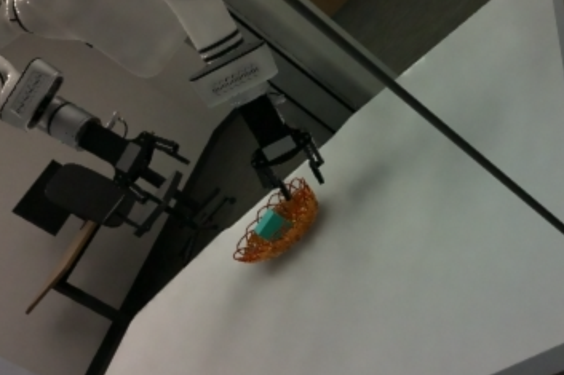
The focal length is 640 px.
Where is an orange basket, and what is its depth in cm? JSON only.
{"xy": [283, 243], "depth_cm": 89.1}
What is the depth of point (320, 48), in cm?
132.4
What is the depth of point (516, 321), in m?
0.458
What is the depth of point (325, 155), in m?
1.055
